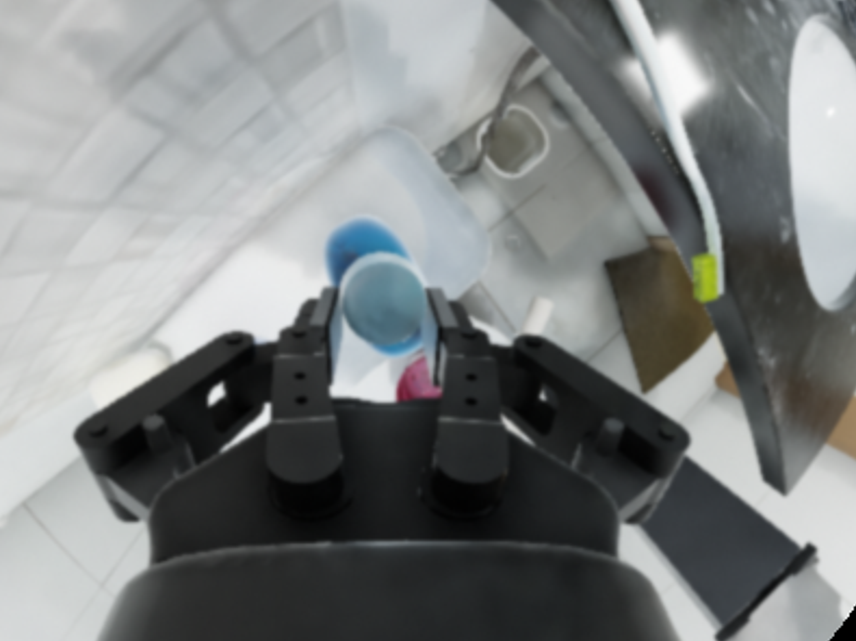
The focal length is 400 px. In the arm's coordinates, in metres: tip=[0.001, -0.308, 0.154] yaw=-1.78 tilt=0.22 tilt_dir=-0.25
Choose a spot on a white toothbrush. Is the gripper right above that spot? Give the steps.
White toothbrush: at (662, 89)
Spot straight below the gripper: (379, 276)
Offset right in the picture ≈ 0.134 m
Offset up in the picture ≈ 0.106 m
Picture right, in the arm's axes = (cos(yaw), sin(yaw)) = (cos(-1.78), sin(-1.78)) = (-0.208, -0.978)
Picture up, in the arm's axes = (-sin(yaw), cos(yaw)) = (0.978, -0.208)
Move = offset right × picture right + offset up × picture up = 0.134 × (-0.208, -0.978) + 0.106 × (0.978, -0.208) = (0.076, -0.153) m
Goal = tip + move = (0.001, -0.308) + (0.076, -0.153) = (0.077, -0.461) m
Distance to move = √(0.076² + (-0.153)²) = 0.171 m
Lined up (within 0.02 m)? 0.171 ≥ 0.02, so no
